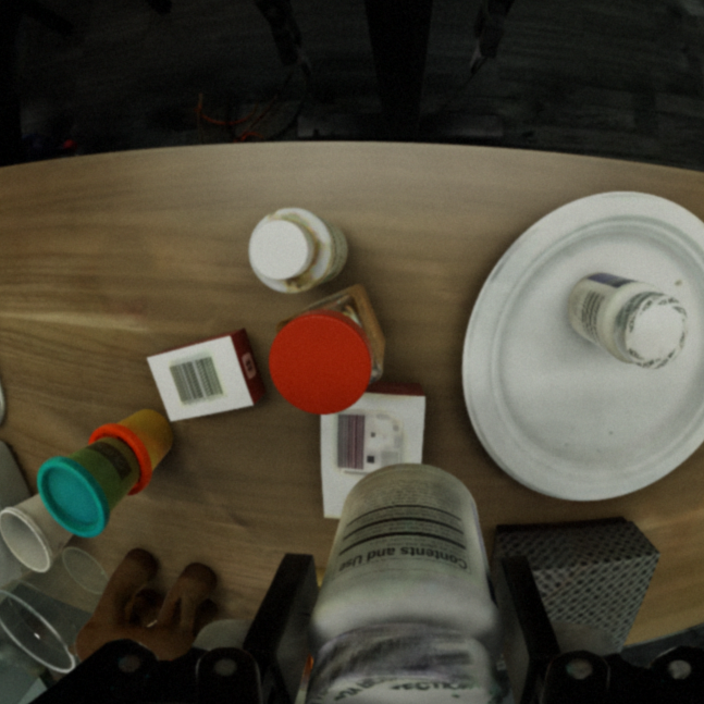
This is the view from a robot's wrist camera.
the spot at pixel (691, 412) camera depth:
11 inches
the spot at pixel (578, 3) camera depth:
41 inches
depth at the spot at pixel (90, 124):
52 inches
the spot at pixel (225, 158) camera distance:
11 inches
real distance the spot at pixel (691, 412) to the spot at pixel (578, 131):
48 inches
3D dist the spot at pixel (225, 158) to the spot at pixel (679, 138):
61 inches
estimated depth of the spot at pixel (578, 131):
46 inches
